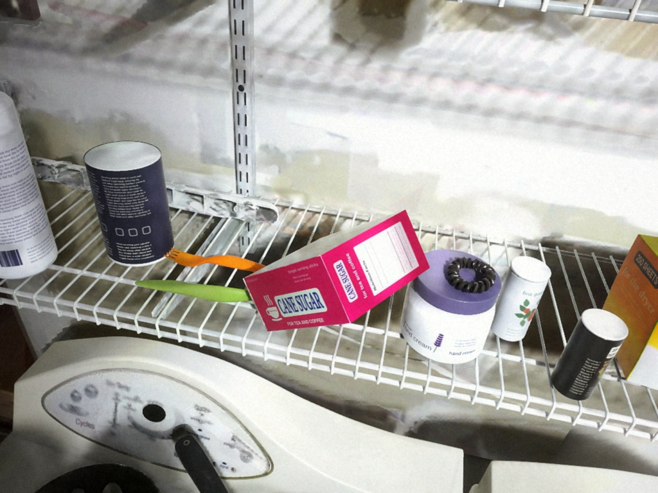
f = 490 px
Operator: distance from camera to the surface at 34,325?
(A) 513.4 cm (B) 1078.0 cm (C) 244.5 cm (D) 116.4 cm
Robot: D
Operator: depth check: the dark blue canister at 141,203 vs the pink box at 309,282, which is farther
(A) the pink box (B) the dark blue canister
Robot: B
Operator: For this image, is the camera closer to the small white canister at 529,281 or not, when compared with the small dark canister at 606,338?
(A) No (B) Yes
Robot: A
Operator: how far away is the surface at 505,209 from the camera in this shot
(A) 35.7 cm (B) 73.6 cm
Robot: B
